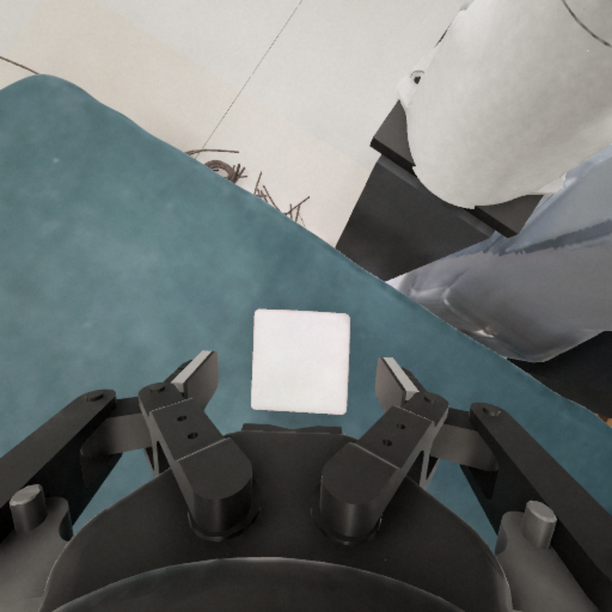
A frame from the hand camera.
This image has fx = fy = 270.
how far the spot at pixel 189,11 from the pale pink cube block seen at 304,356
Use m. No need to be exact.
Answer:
1.52
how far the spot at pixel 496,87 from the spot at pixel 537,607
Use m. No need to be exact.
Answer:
0.25
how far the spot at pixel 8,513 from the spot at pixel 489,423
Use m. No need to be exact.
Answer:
0.12
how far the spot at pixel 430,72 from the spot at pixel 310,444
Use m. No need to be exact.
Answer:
0.29
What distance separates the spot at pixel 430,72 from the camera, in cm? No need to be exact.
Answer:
22
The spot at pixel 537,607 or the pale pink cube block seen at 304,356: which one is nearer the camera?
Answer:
spot at pixel 537,607
